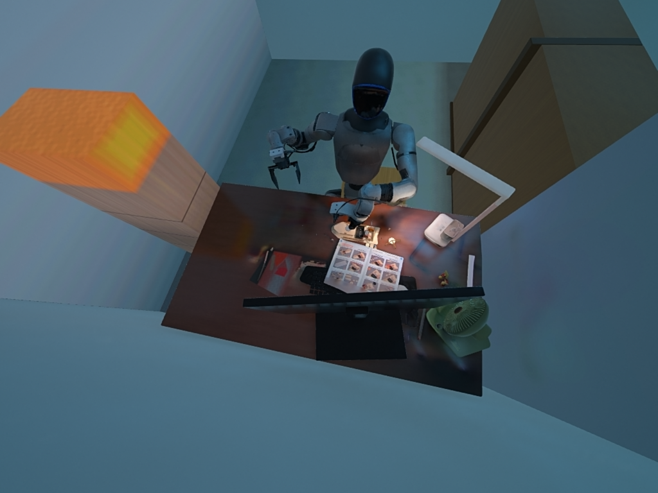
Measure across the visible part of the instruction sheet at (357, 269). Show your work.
Real span ≈ 28.4 cm
Edges: (331, 262), (399, 282)
Apparent span = √((399 − 331)² + (282 − 262)²) = 71 px
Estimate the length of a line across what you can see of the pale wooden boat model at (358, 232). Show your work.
Real span ≈ 21.0 cm
Edges: (331, 228), (377, 235)
Apparent span = √((377 − 331)² + (235 − 228)²) = 47 px
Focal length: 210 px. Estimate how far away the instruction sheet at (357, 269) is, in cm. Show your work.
Distance from the camera = focal length × real span / apparent span = 210 × 28.4 / 71 = 84.0 cm
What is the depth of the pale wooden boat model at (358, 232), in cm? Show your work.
Distance from the camera = focal length × real span / apparent span = 210 × 21.0 / 47 = 93.8 cm
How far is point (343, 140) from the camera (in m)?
0.75
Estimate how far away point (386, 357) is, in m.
0.73
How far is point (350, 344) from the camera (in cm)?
75.8
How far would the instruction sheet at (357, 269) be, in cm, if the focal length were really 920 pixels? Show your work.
Distance from the camera = focal length × real span / apparent span = 920 × 28.4 / 71 = 368.0 cm
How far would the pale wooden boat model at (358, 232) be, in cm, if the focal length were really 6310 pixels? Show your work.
Distance from the camera = focal length × real span / apparent span = 6310 × 21.0 / 47 = 2819.4 cm
